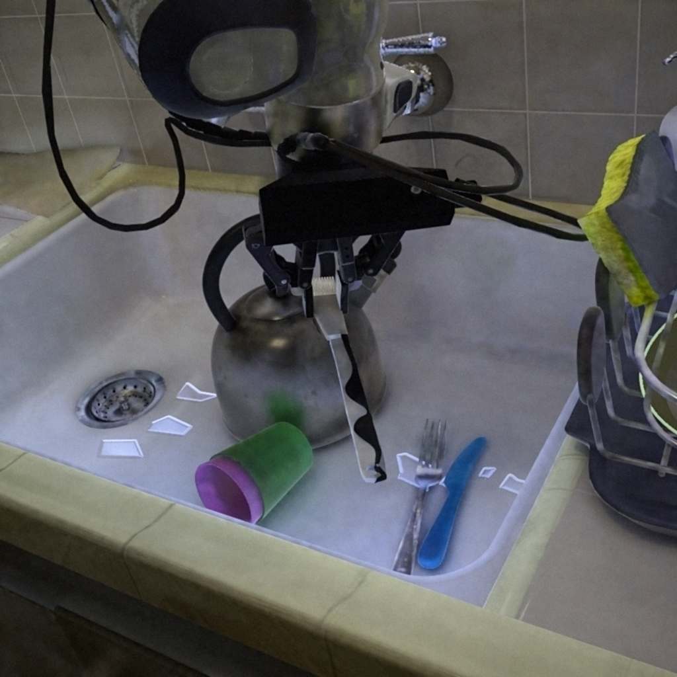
Q: please estimate depth for pixel (196, 125)
[cm]
A: 65.0
Q: Out of the sink drain strainer located at (112, 401) and the faucet lever located at (427, 43), which one is the farther away?
A: sink drain strainer
Q: which is nearer, the sponge located at (640, 200) or the blue utensil located at (426, 558)
A: sponge
Q: How far apart are the sponge located at (640, 200) and the blue utensil located at (426, 558) in real space, point to point? [cm]
A: 37.1
